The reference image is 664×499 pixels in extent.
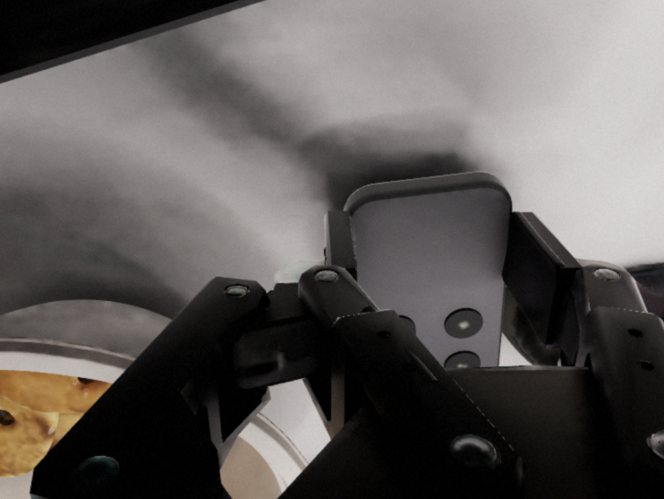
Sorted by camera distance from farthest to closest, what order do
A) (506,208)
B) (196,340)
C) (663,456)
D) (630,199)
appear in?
1. (630,199)
2. (506,208)
3. (196,340)
4. (663,456)

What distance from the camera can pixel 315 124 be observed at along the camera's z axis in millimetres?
170

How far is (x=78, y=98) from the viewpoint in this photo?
0.162 m

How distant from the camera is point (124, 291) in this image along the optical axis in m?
0.202

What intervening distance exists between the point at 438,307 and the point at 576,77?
77 millimetres

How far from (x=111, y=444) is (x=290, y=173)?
0.111 metres

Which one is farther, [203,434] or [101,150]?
[101,150]

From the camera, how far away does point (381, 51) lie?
15.8 centimetres

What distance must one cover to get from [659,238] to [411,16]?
11.6cm

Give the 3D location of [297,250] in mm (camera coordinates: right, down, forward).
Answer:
(-11, 0, 195)

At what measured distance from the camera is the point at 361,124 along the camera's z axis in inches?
6.70

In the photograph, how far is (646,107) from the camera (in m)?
0.171

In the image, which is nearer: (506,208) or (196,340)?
(196,340)

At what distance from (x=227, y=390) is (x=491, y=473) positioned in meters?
0.068

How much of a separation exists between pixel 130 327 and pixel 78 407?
1.81 inches

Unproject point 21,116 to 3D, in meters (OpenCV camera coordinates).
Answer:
(-0.086, -0.037, 0.165)

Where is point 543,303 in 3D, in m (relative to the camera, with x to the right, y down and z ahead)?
(0.051, 0.013, 0.142)

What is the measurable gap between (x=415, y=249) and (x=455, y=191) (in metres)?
0.021

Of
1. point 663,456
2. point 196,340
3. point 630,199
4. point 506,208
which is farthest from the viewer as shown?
point 630,199

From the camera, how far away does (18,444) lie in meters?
0.208

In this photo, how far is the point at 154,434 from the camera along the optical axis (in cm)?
8.2

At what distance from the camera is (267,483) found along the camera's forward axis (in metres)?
0.208

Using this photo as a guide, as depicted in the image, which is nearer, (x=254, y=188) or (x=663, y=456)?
(x=663, y=456)
